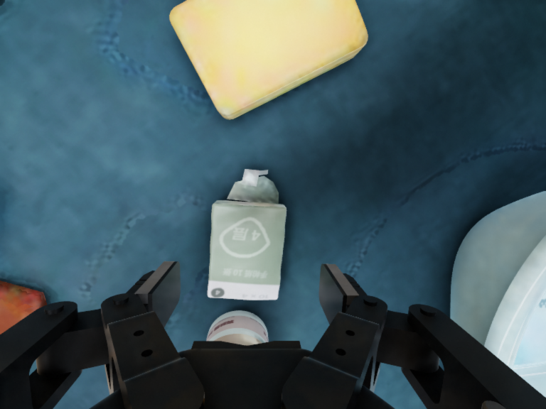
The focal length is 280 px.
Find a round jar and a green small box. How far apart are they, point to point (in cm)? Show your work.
Round jar: pixel (229, 319), depth ≈ 22.2 cm
Green small box: pixel (253, 256), depth ≈ 21.0 cm
Gap across the image ≈ 5.7 cm
Depth gap = 22.2 - 21.0 = 1.2 cm
Distance = √(gap across the image² + depth gap²) = √(5.7² + 1.2²) = 5.8 cm
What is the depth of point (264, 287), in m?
0.215
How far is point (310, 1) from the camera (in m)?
0.176
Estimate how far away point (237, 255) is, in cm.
20.9
